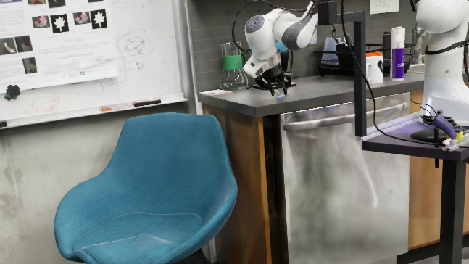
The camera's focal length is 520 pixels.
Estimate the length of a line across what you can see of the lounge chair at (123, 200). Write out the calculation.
Physical size ≈ 75.5 cm
Edges: (56, 209), (237, 185)
Apparent size = √((237 − 56)² + (209 − 185)²) = 183 px
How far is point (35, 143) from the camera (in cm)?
242.2
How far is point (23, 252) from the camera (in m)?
2.52
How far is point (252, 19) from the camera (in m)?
1.73
